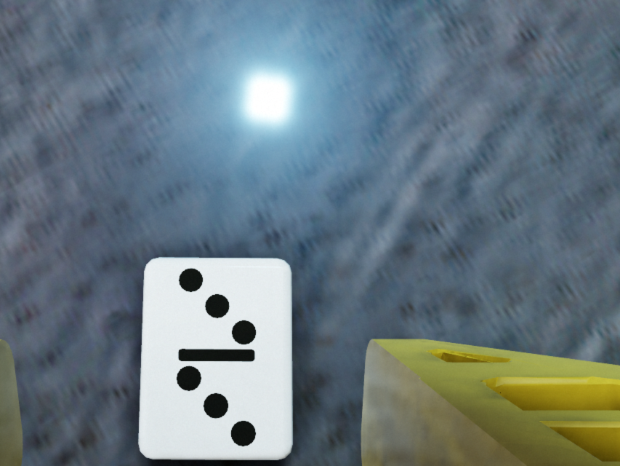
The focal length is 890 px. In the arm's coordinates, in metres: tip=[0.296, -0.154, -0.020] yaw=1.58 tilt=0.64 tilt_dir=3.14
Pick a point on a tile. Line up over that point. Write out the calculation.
Tile: at (196, 359)
Where the gripper would land: (205, 412)
Error right in the picture: about -0.001 m
Error up in the picture: about 0.007 m
Picture right, in the arm's axes = (cos(yaw), sin(yaw)) = (cos(1.58), sin(1.58)) = (-0.009, 1.000)
Picture up, in the arm's axes = (-sin(yaw), cos(yaw)) = (-1.000, -0.009)
Move = error right * picture right + error up * picture up = -0.001 * (-0.009, 1.000) + 0.007 * (-1.000, -0.009) = (-0.007, -0.001) m
New position = tip + move = (0.296, -0.154) + (-0.007, -0.001) = (0.289, -0.155) m
Length of the move = sqrt((-0.007)^2 + (-0.001)^2) = 0.007 m
Lined up to begin with (within 0.02 m)? 0.007 < 0.02, so yes
